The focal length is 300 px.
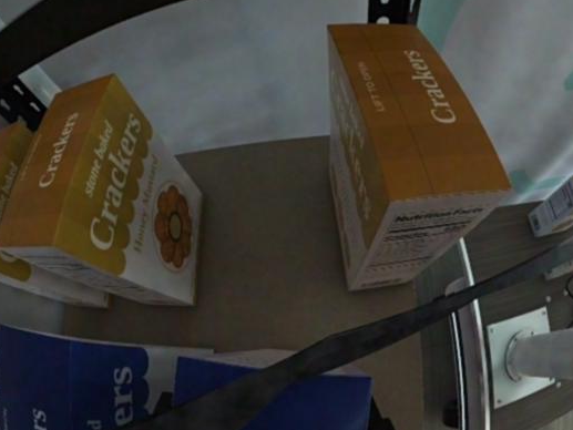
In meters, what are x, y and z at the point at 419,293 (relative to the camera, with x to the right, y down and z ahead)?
(0.479, 0.274, 0.976)

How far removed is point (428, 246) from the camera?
18.0 centimetres

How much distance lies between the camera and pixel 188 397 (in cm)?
8.5

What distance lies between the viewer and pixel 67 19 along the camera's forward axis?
0.18 m

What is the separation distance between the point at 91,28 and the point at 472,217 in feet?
1.12

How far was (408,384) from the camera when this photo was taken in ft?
0.84

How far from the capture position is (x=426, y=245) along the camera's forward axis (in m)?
0.18

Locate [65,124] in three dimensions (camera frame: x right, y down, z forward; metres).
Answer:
(-0.154, -0.066, 0.164)

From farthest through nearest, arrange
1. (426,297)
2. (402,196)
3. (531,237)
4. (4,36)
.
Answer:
(426,297) > (531,237) > (4,36) > (402,196)

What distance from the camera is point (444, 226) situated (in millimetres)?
148

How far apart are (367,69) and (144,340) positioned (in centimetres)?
34.7

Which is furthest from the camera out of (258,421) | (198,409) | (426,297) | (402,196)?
(426,297)

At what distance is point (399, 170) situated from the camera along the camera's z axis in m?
0.12

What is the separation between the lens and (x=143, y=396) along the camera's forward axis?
0.15m

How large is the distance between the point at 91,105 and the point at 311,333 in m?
0.28

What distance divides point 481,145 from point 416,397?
25.5 cm

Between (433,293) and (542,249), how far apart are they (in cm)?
44.7

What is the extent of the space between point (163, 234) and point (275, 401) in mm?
211

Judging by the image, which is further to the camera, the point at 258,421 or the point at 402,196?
the point at 402,196

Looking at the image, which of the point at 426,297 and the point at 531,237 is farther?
the point at 426,297

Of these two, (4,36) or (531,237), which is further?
(531,237)

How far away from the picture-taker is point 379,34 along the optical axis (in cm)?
16.4

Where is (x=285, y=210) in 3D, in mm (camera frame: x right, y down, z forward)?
(-1, -6, 352)
